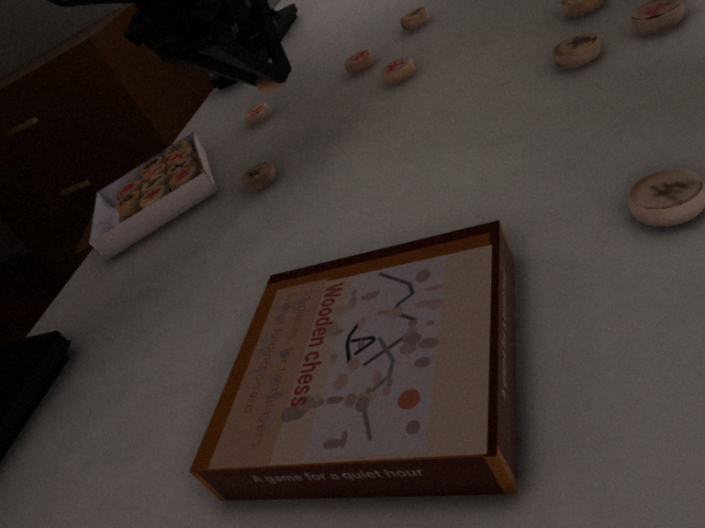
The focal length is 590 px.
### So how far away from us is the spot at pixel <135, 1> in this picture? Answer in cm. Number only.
36

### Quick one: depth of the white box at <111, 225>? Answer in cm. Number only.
53

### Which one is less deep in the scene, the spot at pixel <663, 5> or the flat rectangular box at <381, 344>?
flat rectangular box at <381, 344>

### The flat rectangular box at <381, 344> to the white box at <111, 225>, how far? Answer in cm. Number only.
39

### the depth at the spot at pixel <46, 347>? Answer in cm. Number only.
37

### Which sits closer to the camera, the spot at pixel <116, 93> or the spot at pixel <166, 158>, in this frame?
spot at pixel <166, 158>

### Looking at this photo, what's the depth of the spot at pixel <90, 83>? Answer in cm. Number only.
175

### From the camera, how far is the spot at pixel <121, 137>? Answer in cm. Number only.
186

